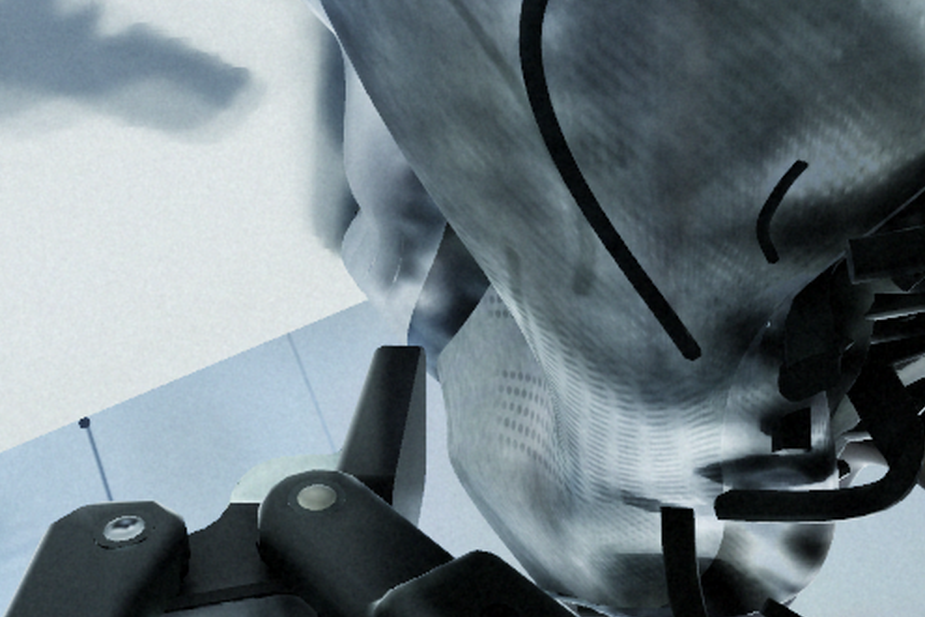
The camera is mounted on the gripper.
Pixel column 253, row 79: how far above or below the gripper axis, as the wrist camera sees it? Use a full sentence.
In the gripper's frame, pixel column 253, row 79 sits relative to its pointing line, up or down, at 45 millimetres up.
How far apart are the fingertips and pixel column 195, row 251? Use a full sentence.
Measured at the fingertips, my distance to pixel column 195, row 251 is 107 millimetres.
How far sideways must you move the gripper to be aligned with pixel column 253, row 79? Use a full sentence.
The side-to-side move that centers the gripper on pixel column 253, row 79 is 71 millimetres to the left.
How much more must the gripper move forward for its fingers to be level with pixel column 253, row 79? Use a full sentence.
The along-axis distance from the fingertips to pixel column 253, row 79 works out to 7 millimetres.
